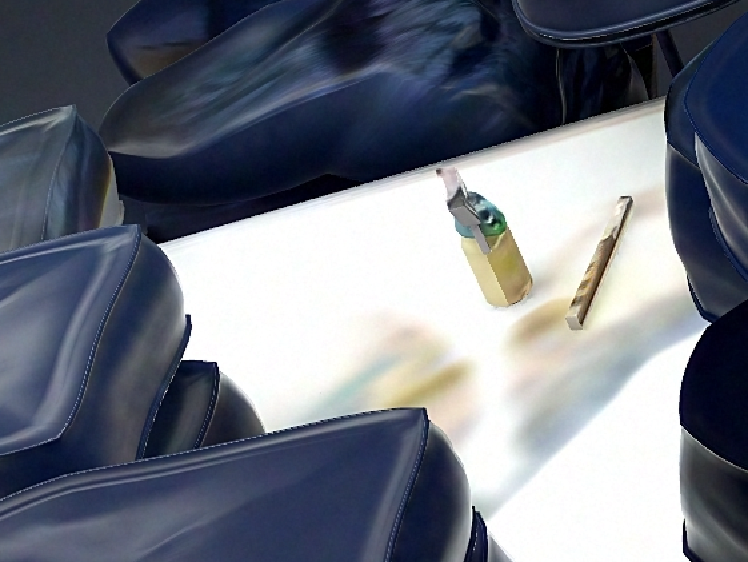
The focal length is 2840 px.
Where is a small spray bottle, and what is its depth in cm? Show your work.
Location: (491, 274)
Endpoints: (453, 166), (514, 302)
Size in pixels = √((514 − 453)² + (302 − 166)²) = 149 px
True size ≈ 14.4 cm
Distance = focal length × true size / size in pixels = 2840 × 14.4 / 149 = 274.5 cm
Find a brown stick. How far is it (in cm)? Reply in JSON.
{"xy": [594, 285], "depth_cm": 262.3}
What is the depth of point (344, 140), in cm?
305.1
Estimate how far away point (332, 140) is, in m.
3.05
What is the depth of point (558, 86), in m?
2.93
